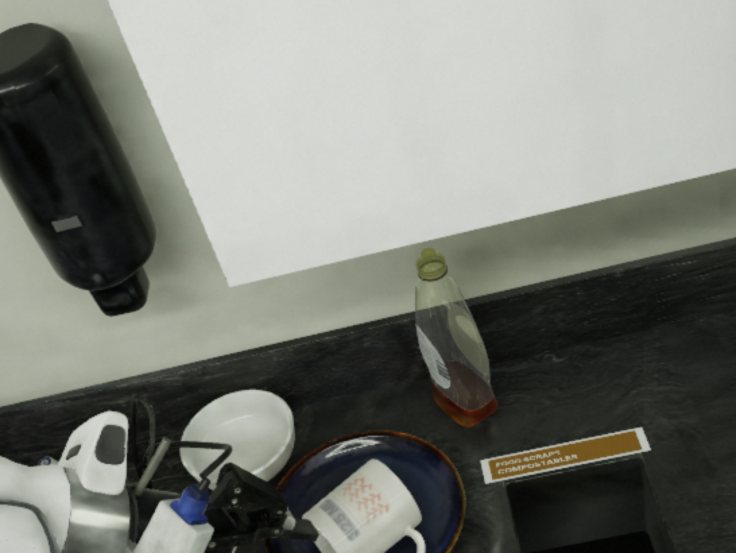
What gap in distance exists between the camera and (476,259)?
1125mm

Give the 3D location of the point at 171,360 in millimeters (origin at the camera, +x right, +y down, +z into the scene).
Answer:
(-235, 101, 1183)

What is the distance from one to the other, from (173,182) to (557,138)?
502 mm

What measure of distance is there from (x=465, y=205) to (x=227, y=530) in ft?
1.065

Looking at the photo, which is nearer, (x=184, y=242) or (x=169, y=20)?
(x=169, y=20)

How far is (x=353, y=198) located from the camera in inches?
25.95

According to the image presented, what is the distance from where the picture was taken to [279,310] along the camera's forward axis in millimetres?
1148

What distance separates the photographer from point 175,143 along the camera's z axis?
621 mm

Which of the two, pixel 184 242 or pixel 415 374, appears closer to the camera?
pixel 184 242

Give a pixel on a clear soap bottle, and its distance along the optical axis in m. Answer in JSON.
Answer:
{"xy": [456, 328], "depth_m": 1.052}

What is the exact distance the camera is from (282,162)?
0.636m

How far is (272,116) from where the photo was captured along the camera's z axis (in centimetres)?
61.5

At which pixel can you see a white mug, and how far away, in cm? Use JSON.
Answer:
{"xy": [345, 521], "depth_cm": 98.8}

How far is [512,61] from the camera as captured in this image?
0.604 m

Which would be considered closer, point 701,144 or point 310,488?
point 701,144

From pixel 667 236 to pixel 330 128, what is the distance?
0.621m

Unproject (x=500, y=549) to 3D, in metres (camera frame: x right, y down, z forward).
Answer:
(0.134, 0.277, 1.021)

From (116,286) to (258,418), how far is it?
301 millimetres

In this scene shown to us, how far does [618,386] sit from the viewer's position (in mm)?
1146
